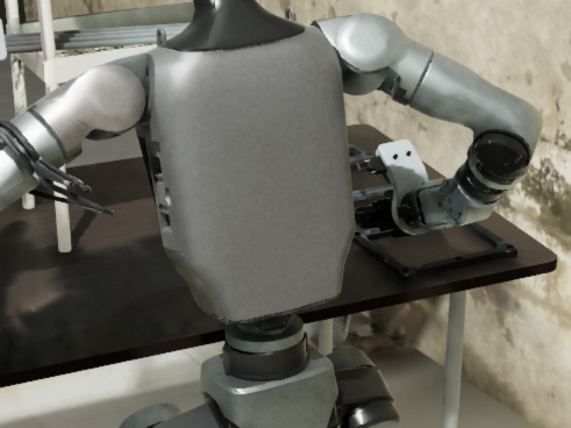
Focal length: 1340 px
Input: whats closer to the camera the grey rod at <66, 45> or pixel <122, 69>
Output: Pixel <122, 69> is in front.
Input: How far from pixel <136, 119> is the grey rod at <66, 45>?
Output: The distance is about 0.43 metres.
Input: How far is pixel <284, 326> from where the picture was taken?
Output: It's about 1.42 metres away.
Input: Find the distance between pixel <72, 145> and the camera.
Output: It's about 1.31 metres away.
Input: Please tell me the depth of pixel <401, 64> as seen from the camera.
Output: Its depth is about 1.42 metres.
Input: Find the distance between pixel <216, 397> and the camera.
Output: Around 1.43 metres.
